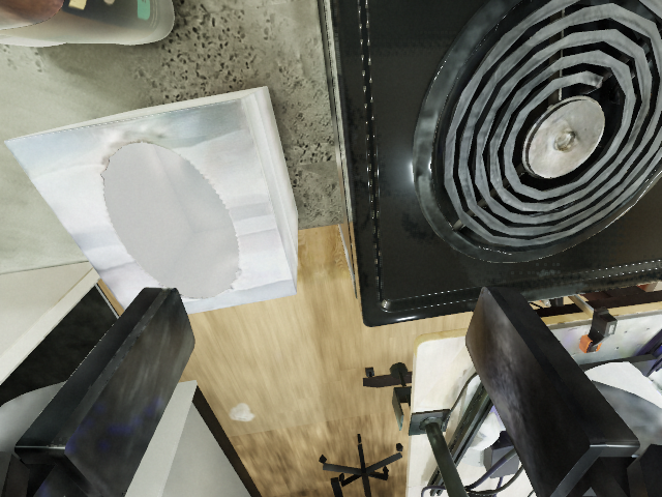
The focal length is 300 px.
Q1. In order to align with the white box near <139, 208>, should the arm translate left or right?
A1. left

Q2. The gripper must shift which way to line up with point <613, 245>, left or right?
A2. right

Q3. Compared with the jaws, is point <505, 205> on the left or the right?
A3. right

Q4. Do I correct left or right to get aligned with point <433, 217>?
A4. right

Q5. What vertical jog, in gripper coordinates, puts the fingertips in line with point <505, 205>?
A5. down by 6.0 cm

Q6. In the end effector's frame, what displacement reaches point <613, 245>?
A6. right by 28.5 cm, down by 9.7 cm and forward by 18.8 cm

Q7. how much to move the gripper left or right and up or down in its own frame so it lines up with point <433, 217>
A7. right by 8.9 cm and down by 5.5 cm

